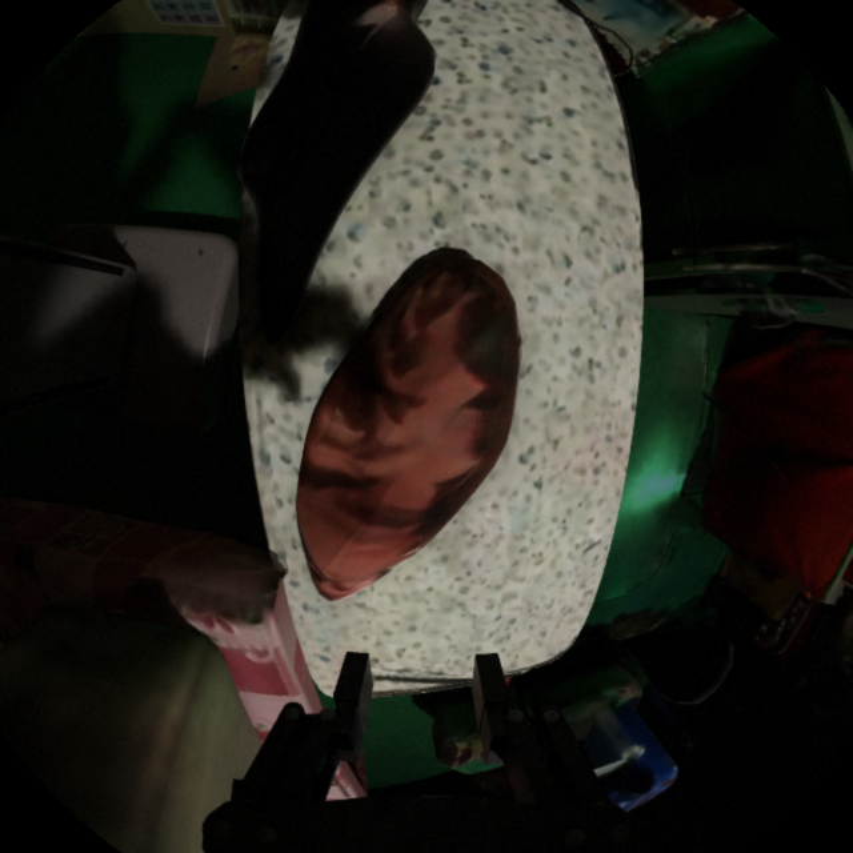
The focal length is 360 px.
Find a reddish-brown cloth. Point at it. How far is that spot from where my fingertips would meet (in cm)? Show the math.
Where the fingertips would meet: at (422, 679), depth ≈ 9.7 cm
Reddish-brown cloth: at (399, 384), depth ≈ 20.3 cm
Forward = object depth − fingertip depth = 20.3 − 9.7 = 10.6 cm
Right of the fingertips ≈ -1.4 cm
Down from the fingertips ≈ -10.5 cm
Straight-line distance = √(forward² + right² + down²) = √(10.6² + (-1.4)² + (-10.5)²) = 15.0 cm
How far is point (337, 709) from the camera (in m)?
0.08
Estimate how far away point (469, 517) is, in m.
0.27
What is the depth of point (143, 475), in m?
0.84
